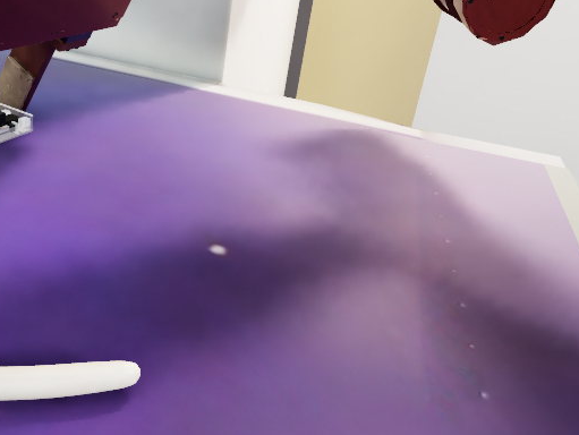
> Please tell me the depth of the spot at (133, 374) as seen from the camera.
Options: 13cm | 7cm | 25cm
25cm
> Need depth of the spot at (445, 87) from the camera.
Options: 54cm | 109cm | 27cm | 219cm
219cm
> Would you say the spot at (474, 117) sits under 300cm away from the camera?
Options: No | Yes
Yes
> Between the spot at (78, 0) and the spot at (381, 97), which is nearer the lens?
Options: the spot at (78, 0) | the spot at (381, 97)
the spot at (78, 0)
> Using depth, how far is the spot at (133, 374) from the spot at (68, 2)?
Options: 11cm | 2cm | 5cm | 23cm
23cm
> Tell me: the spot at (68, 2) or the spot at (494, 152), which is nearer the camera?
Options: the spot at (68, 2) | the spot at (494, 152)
the spot at (68, 2)
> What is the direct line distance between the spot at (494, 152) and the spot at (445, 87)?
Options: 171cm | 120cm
171cm
